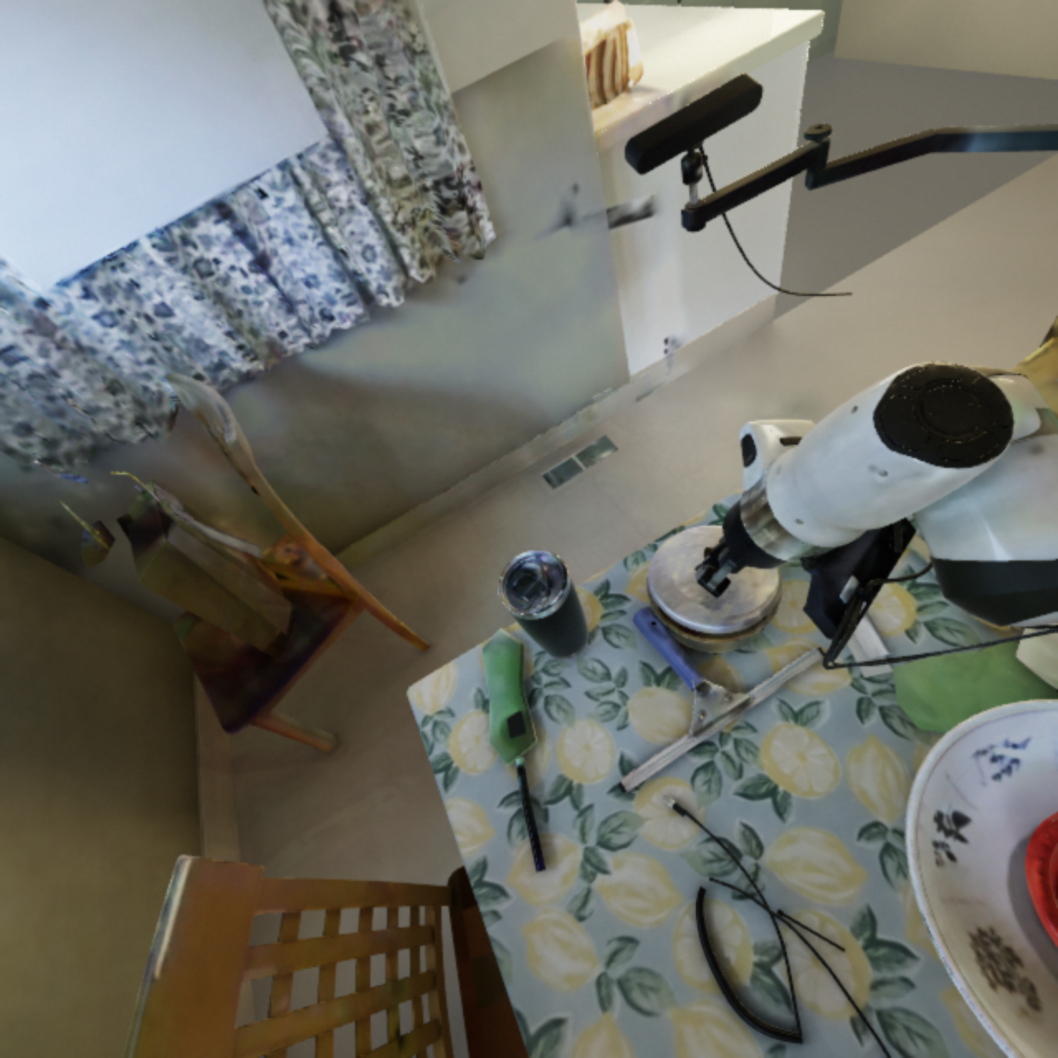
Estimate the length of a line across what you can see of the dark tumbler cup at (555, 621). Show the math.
Physical size ~ 7.6 cm
Endpoints: (530, 637), (581, 605)
Apparent size = sqrt((581 - 530)**2 + (637 - 605)**2) = 60 px
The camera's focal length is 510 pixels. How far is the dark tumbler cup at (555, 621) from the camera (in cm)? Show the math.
Depth = focal length * physical size / apparent size = 510 * 7.6 / 60 = 64.6 cm
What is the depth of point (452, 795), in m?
0.661
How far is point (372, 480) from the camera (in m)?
1.716
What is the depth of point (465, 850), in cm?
62.1
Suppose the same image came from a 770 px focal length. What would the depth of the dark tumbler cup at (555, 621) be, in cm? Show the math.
Depth = focal length * physical size / apparent size = 770 * 7.6 / 60 = 97.5 cm
